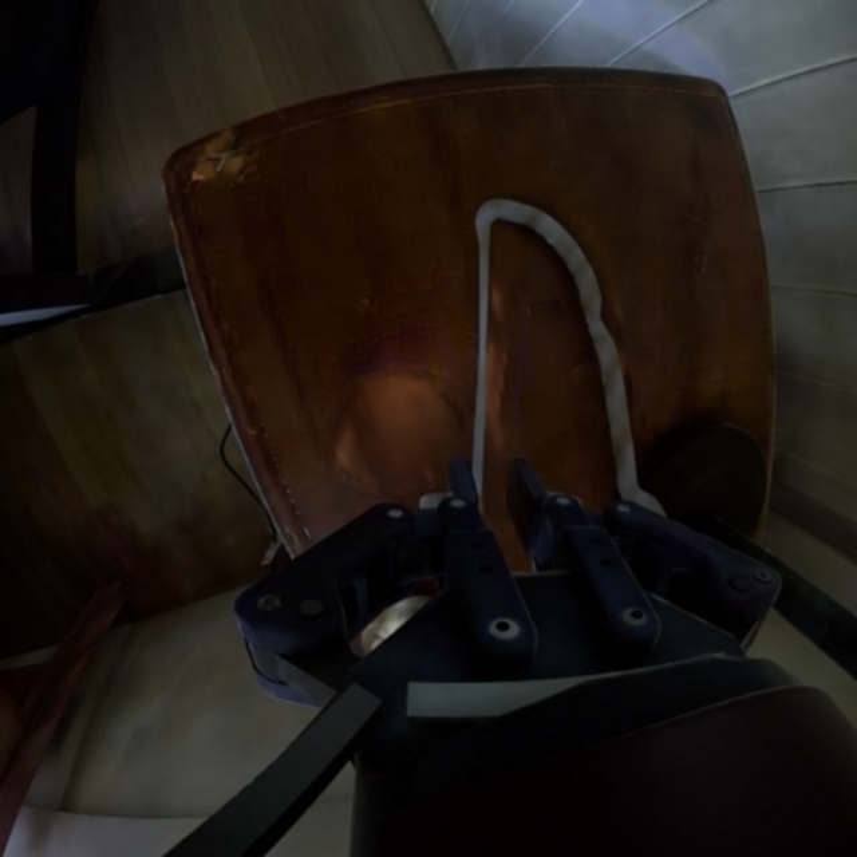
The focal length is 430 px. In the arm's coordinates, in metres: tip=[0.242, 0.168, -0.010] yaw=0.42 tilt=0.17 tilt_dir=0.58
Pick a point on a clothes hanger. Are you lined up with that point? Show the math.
Clothes hanger: pixel (609, 382)
Going straight down, the gripper lands at: (451, 437)
Offset right in the picture ≈ 0.080 m
Offset up in the picture ≈ 0.034 m
Picture right, in the arm's axes = (cos(yaw), sin(yaw)) = (cos(0.42), sin(0.42)) = (0.913, 0.408)
Picture up, in the arm's axes = (-sin(yaw), cos(yaw)) = (-0.408, 0.913)
Move = offset right × picture right + offset up × picture up = 0.080 × (0.913, 0.408) + 0.034 × (-0.408, 0.913) = (0.059, 0.064) m
Target = tip + move = (0.242, 0.168) + (0.059, 0.064) = (0.301, 0.232) m
Length of the move = √(0.059² + 0.064²) = 0.087 m
Lined up (within 0.02 m)? 0.087 ≥ 0.02, so no
